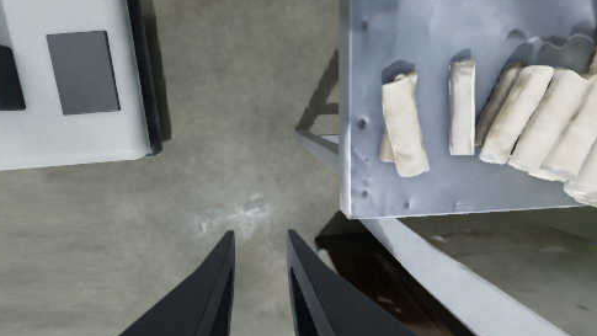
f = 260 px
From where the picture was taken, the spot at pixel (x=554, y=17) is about 30.9 cm away.
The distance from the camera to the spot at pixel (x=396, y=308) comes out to 66.3 cm.
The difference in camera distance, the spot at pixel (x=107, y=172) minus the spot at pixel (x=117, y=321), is -12.9 cm.
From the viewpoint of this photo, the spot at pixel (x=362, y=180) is 31.3 cm away.
